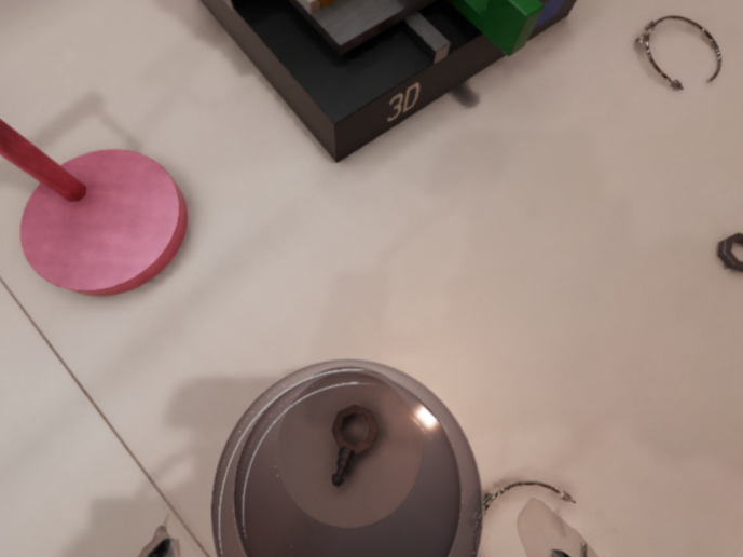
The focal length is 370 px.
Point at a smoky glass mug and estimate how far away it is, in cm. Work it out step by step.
Position in the image: (328, 537)
Endpoints: (211, 531), (480, 537)
Size in the image = √((480 − 211)² + (537 − 531)²) = 269 px
Actual size ≈ 6.2 cm
Depth = focal length × actual size ÷ size in the image = 370 × 6.2 ÷ 269 = 8.5 cm
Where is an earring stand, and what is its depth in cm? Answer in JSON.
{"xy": [106, 220], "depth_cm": 19.6}
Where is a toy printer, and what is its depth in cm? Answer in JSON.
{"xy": [336, 81], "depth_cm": 19.4}
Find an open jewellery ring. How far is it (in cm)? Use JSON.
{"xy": [674, 83], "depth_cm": 23.4}
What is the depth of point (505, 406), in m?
0.184
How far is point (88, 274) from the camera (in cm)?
18.8
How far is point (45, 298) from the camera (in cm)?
19.7
